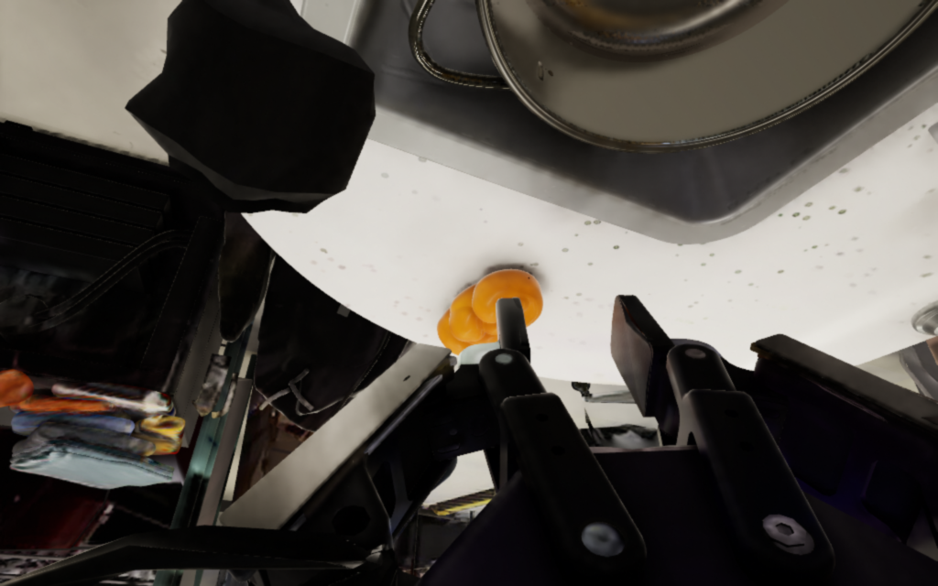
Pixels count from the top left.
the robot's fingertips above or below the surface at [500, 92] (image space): below
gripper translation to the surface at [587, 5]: right by 16 millimetres, up by 98 millimetres, forward by 83 millimetres
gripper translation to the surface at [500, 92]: left by 20 millimetres, up by 67 millimetres, forward by 59 millimetres
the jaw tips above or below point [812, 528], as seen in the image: above
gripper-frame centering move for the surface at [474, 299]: left by 29 millimetres, down by 27 millimetres
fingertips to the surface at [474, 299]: 83 millimetres
